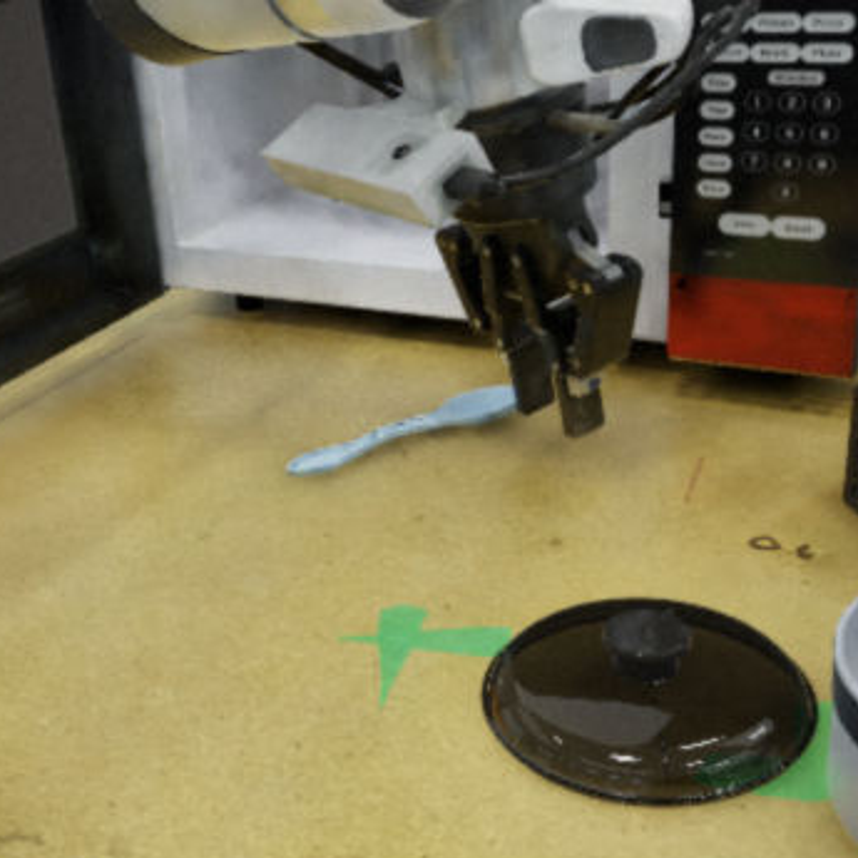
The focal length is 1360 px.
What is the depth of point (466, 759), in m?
0.50
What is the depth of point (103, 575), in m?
0.65
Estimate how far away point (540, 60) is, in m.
0.58
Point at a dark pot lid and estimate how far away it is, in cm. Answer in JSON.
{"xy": [719, 685], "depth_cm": 49.8}
